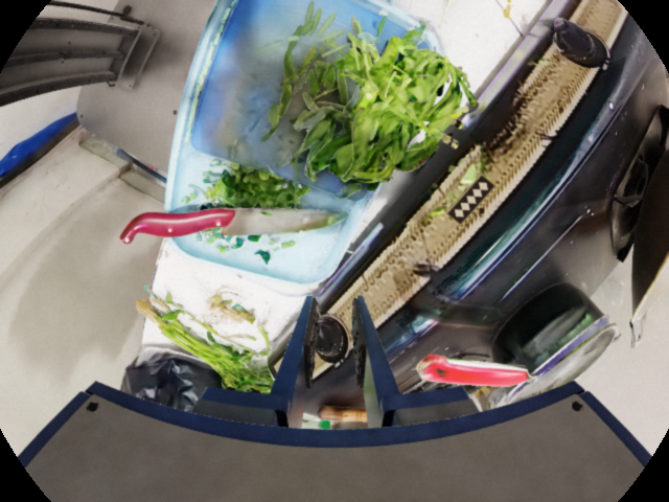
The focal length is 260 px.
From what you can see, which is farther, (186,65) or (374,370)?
(186,65)

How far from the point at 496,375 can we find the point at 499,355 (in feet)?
0.30

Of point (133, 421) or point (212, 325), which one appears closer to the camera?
point (133, 421)

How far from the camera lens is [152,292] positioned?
0.31 meters

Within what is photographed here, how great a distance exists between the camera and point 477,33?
17.1cm

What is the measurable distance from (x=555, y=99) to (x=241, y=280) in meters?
0.39

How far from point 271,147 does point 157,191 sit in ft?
3.36

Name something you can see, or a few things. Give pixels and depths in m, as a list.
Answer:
- light blue cutting board tray (306,252): 0.298 m
- blue elongated cover (72,123): 0.488 m
- red handled strainer (470,370): 0.155 m
- dark round container (536,320): 0.198 m
- kitchen knife (184,227): 0.223 m

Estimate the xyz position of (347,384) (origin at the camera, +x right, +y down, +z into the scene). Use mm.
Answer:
(15, 156, 279)

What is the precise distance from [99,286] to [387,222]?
0.76 meters

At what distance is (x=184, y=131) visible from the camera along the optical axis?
0.599 feet

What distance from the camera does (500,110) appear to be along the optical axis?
0.570 feet

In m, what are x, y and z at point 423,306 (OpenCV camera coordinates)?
(0.079, 0.050, 0.219)

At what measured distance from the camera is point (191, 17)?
0.38 meters

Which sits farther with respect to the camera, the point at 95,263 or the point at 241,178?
the point at 95,263

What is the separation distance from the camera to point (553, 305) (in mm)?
192

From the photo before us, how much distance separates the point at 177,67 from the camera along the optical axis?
44.9 centimetres

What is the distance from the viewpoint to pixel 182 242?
0.827 feet
